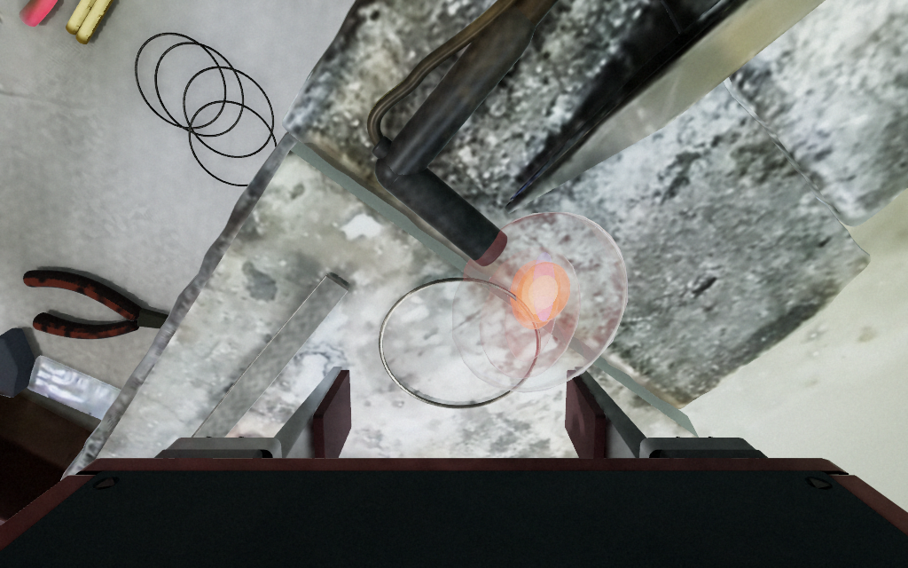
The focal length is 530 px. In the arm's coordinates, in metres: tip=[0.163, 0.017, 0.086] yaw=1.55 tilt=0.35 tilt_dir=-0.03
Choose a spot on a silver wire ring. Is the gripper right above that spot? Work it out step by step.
Silver wire ring: at (433, 404)
Spot straight below the gripper: (458, 373)
Offset right in the image: about -0.011 m
Offset up in the image: about -0.014 m
Image right, in the arm's axes = (cos(yaw), sin(yaw)) = (cos(1.55), sin(1.55)) = (0.021, 1.000)
Image up, in the arm's axes = (-sin(yaw), cos(yaw)) = (-1.000, 0.021)
Move = offset right * image right + offset up * image up = -0.011 * (0.021, 1.000) + (-0.014) * (-1.000, 0.021) = (0.014, -0.011) m
Goal = tip + move = (0.163, 0.017) + (0.014, -0.011) = (0.177, 0.006) m
Length of the move = sqrt(0.014^2 + (-0.011)^2) = 0.018 m
Lined up (within 0.02 m)? 0.018 < 0.02, so yes
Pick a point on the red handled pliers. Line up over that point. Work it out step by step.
Red handled pliers: at (154, 317)
Spot straight below the gripper: (458, 373)
Offset right in the image: about -0.247 m
Offset up in the image: about -0.102 m, ignoring height (the point only appears above the landing spot because of the viewpoint)
Image right, in the arm's axes = (cos(yaw), sin(yaw)) = (cos(1.55), sin(1.55)) = (0.021, 1.000)
Image up, in the arm's axes = (-sin(yaw), cos(yaw)) = (-1.000, 0.021)
Move = offset right * image right + offset up * image up = -0.247 * (0.021, 1.000) + (-0.102) * (-1.000, 0.021) = (0.097, -0.249) m
Goal = tip + move = (0.163, 0.017) + (0.097, -0.249) = (0.260, -0.232) m
Length of the move = sqrt(0.097^2 + (-0.249)^2) = 0.267 m
Lined up before moving (within 0.02 m)? 0.267 >= 0.02, so no
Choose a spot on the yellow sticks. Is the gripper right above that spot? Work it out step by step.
Yellow sticks: at (86, 22)
Spot straight below the gripper: (458, 373)
Offset right in the image: about -0.234 m
Offset up in the image: about 0.113 m
Image right, in the arm's axes = (cos(yaw), sin(yaw)) = (cos(1.55), sin(1.55)) = (0.021, 1.000)
Image up, in the arm's axes = (-sin(yaw), cos(yaw)) = (-1.000, 0.021)
Move = offset right * image right + offset up * image up = -0.234 * (0.021, 1.000) + 0.113 * (-1.000, 0.021) = (-0.118, -0.232) m
Goal = tip + move = (0.163, 0.017) + (-0.118, -0.232) = (0.045, -0.215) m
Length of the move = sqrt((-0.118)^2 + (-0.232)^2) = 0.260 m
Lined up (within 0.02 m)? 0.260 >= 0.02, so no
